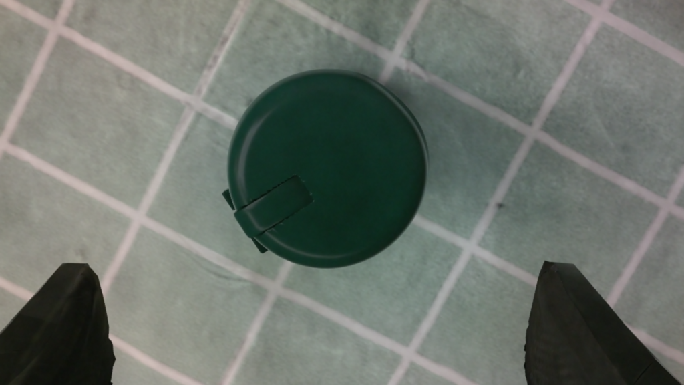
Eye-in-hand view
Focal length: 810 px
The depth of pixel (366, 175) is 141 mm.
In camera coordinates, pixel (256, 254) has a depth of 245 mm.
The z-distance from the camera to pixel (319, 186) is 141 mm.
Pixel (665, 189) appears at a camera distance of 246 mm.
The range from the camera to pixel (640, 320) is 251 mm.
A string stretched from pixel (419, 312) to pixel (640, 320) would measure 69 mm.
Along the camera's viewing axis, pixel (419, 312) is 252 mm out.
